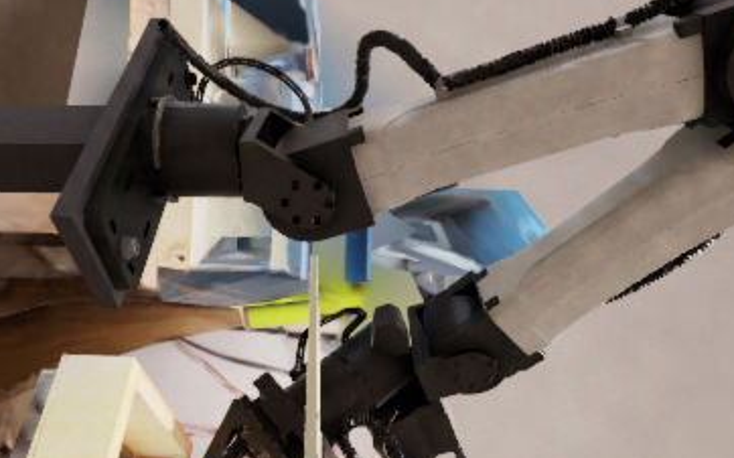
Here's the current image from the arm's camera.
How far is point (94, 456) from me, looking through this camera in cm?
26.0 centimetres
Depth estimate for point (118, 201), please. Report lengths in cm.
30.8 centimetres
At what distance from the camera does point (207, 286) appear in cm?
58.5 centimetres
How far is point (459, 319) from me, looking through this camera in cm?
42.0 centimetres
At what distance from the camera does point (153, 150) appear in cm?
34.2 centimetres
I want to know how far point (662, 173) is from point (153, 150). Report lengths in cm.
31.8 centimetres
